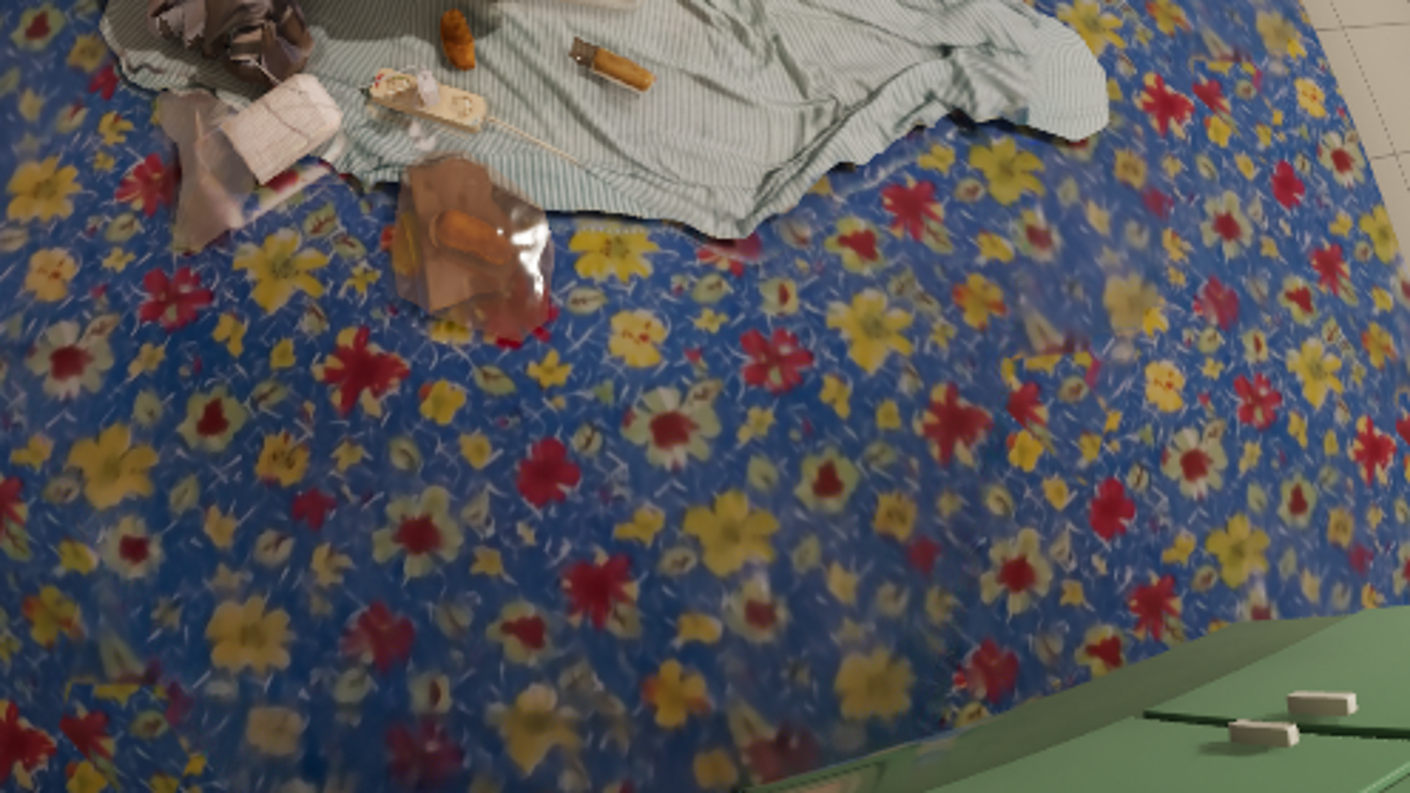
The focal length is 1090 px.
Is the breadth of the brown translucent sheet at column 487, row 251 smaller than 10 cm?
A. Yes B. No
B.
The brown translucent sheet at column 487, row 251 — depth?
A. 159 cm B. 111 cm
A.
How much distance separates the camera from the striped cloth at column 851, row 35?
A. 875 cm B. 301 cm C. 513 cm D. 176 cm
D.
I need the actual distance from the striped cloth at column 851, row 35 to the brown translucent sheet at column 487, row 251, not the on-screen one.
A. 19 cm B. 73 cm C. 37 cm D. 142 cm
B.
